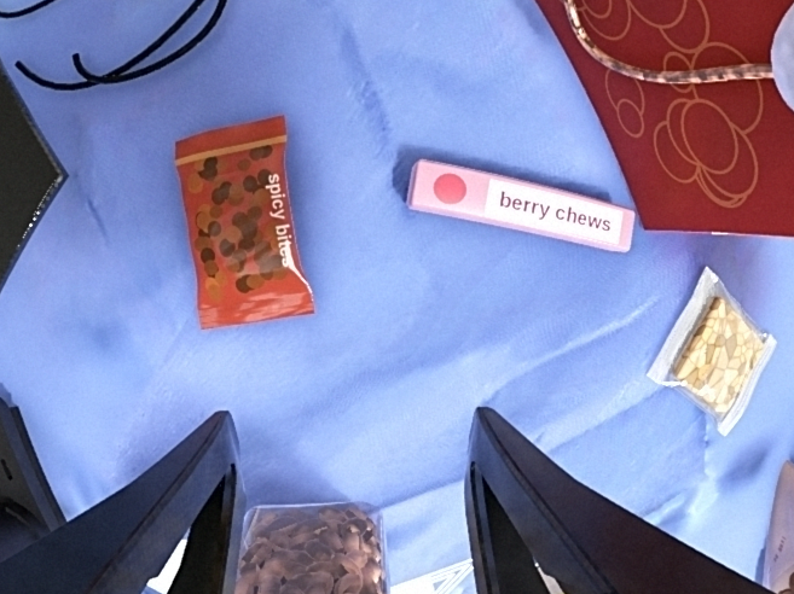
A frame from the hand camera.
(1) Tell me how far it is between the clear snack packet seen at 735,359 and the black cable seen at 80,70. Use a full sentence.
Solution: From the clear snack packet seen at 735,359 to the black cable seen at 80,70 it is 0.396 m.
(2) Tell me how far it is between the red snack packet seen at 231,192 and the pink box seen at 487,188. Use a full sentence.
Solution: From the red snack packet seen at 231,192 to the pink box seen at 487,188 it is 0.111 m.
